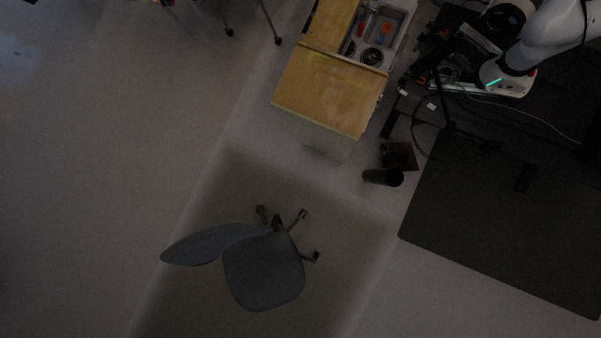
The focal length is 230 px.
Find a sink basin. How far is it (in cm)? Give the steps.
Location: (370, 37)
Endpoints: (376, 46), (394, 6)
Size in the image = √((394 − 376)² + (46 − 6)²) = 44 px
True size ≈ 25.4 cm
Distance from the camera = focal length × true size / size in the image = 230 × 25.4 / 44 = 132.8 cm
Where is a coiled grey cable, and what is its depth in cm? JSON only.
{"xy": [459, 73], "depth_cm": 108.5}
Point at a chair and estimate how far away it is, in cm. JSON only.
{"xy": [262, 250], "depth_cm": 138.1}
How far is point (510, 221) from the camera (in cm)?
168.8
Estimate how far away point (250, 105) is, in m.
2.009
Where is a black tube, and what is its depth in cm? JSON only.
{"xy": [379, 175], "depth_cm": 144.5}
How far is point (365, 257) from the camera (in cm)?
181.2
